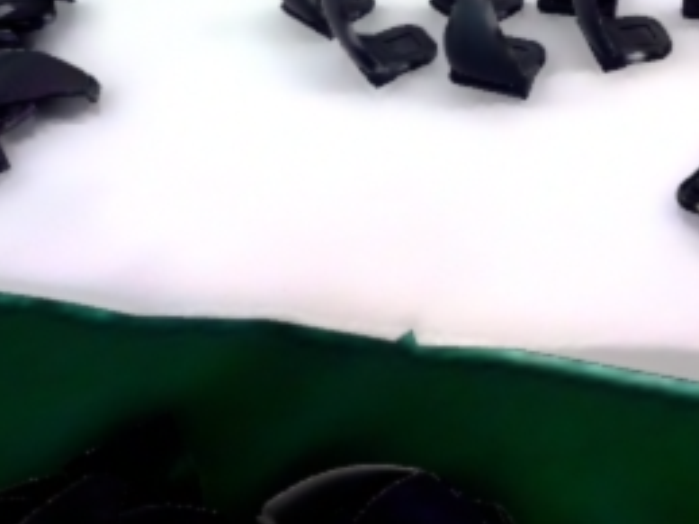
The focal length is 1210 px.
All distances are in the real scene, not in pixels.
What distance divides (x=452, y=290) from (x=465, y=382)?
49mm

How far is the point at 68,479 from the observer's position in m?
0.454

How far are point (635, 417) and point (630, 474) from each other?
0.026m

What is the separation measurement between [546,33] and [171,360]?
0.884 feet

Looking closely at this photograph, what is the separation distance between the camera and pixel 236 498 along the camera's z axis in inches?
17.82

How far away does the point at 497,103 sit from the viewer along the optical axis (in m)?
0.594

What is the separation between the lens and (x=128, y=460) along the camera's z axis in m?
0.459

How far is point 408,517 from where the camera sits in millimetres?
394

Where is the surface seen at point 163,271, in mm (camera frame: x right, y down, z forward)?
(-81, 4, 545)

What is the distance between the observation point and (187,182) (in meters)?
0.588

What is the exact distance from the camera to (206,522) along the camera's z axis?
16.31 inches

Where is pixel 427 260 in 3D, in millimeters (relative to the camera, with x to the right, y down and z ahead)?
(34, -1, 522)

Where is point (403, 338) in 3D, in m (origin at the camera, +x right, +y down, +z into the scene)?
(0.022, 0.031, 0.494)

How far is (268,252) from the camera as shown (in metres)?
0.543

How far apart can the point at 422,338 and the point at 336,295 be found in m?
0.047

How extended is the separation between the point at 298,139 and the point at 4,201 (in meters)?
0.143

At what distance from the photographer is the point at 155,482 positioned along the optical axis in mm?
455

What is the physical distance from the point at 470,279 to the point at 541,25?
7.58 inches
